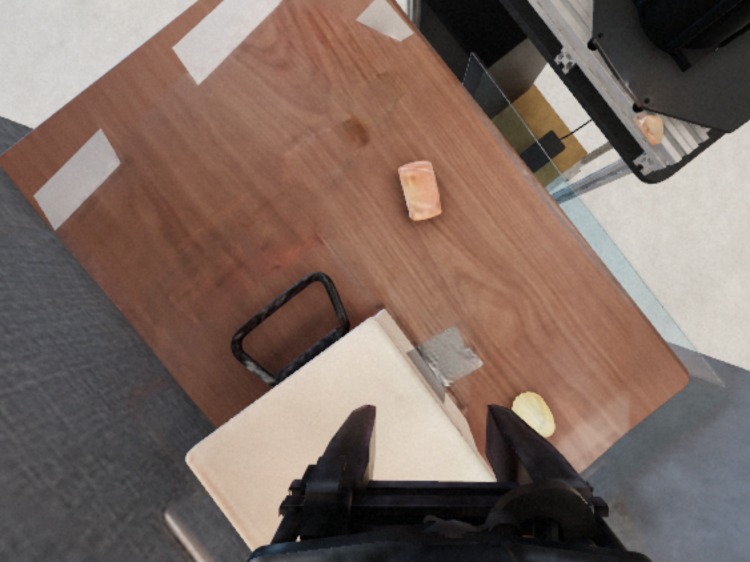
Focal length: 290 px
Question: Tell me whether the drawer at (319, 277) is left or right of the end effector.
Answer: left

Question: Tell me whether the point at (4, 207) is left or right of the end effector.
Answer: left

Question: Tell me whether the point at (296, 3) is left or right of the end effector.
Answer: left

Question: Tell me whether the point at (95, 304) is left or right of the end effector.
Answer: left

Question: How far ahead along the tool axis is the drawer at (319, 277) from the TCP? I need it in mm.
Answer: 97 millimeters

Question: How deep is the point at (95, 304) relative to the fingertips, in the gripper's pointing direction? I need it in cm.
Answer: 13.1 centimeters

